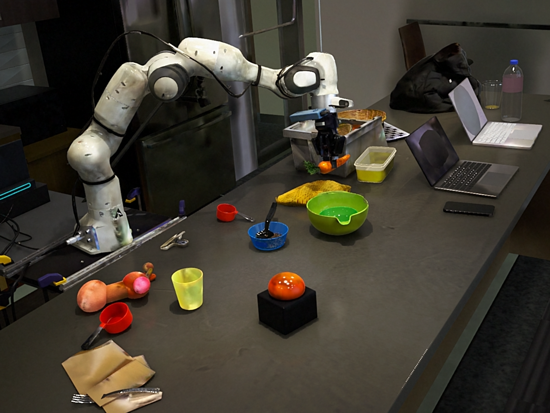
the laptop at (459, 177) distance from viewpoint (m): 2.22
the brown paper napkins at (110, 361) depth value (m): 1.40
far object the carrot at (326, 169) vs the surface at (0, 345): carrot at (326, 169)
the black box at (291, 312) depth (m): 1.43
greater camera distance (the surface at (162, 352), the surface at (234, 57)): surface at (234, 57)
